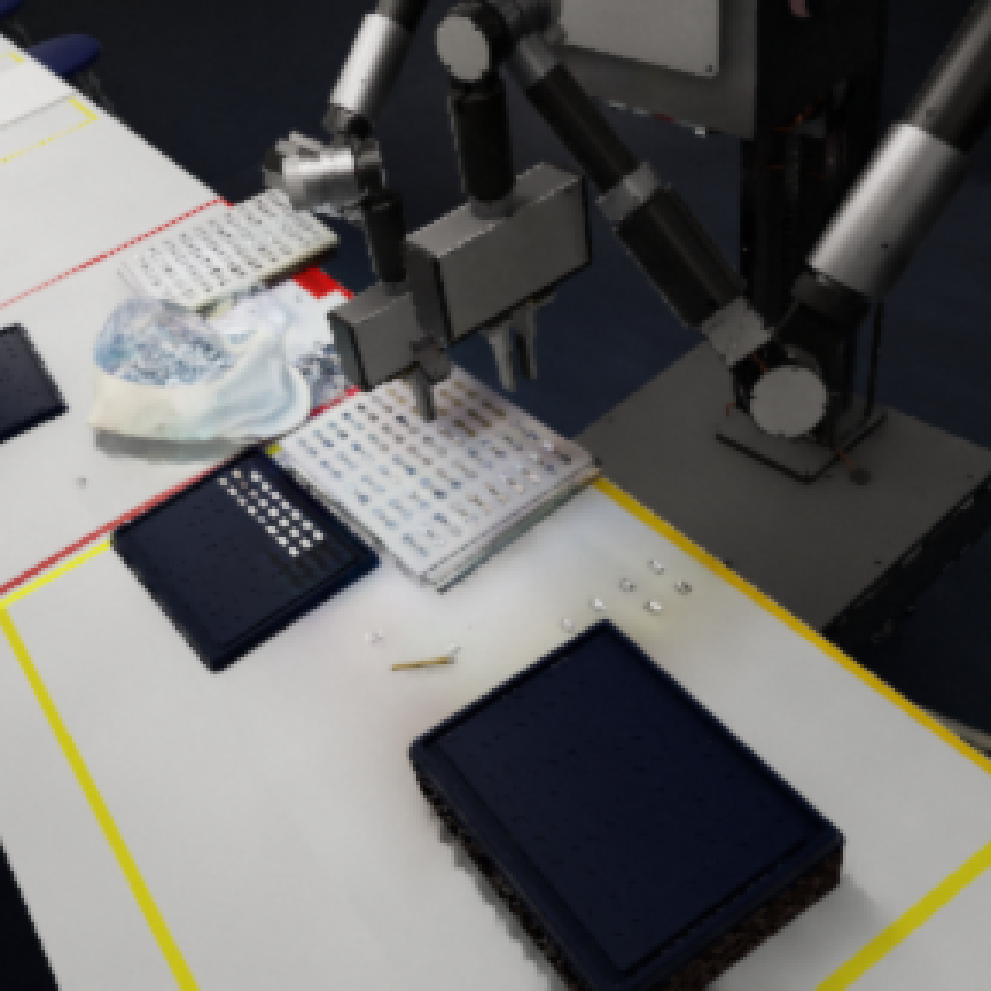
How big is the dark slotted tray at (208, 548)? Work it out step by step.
Real size ≈ 20.3 cm
Edges: (158, 607), (319, 499)
Size in the image = sqrt((319 - 158)^2 + (607 - 499)^2) = 194 px
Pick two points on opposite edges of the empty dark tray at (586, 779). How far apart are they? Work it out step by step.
Real size ≈ 25.5 cm
Edges: (527, 668), (730, 932)
Size in the image = sqrt((730 - 527)^2 + (932 - 668)^2) = 333 px
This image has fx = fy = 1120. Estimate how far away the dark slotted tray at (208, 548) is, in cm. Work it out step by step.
Distance = focal length * real size / size in the image = 1120 * 20.3 / 194 = 117.2 cm
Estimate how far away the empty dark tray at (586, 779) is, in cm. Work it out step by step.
Distance = focal length * real size / size in the image = 1120 * 25.5 / 333 = 85.8 cm
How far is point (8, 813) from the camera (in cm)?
100.4
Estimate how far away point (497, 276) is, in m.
0.885
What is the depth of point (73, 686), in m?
1.098
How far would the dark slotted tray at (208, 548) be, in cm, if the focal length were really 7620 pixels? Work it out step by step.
Distance = focal length * real size / size in the image = 7620 * 20.3 / 194 = 797.4 cm
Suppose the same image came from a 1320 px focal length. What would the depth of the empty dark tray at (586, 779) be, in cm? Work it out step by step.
Distance = focal length * real size / size in the image = 1320 * 25.5 / 333 = 101.1 cm
